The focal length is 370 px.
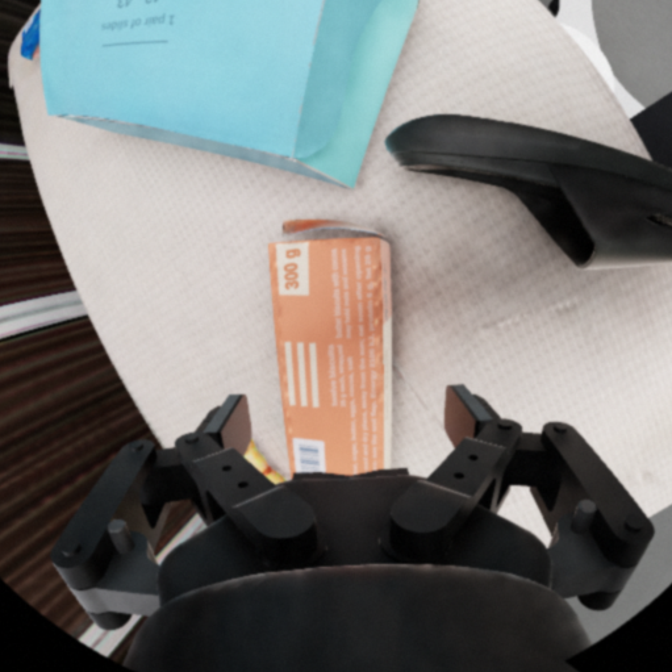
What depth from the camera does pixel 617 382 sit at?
258 mm

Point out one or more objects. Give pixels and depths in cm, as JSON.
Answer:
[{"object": "orange snack box", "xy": [343, 374], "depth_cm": 27.2}]

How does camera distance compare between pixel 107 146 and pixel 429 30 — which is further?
pixel 107 146

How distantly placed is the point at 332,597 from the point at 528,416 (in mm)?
313

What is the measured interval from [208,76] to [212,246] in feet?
0.579

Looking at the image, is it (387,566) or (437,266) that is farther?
(437,266)

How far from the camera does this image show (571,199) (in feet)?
0.530

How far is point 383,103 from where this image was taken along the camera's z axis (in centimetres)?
26.3

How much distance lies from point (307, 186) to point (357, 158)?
0.052 metres

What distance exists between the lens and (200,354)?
357mm

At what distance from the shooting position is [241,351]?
13.52 inches

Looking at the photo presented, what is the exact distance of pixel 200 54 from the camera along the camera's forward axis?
0.534 ft

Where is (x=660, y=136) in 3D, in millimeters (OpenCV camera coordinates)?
(390, -249, 274)

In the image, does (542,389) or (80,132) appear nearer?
(542,389)

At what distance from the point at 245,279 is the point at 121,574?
28.8 cm

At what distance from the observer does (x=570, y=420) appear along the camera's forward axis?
27.7 centimetres

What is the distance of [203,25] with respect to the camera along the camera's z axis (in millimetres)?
149

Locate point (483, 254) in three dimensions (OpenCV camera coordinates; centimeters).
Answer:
(11.6, -6.6, 27.1)
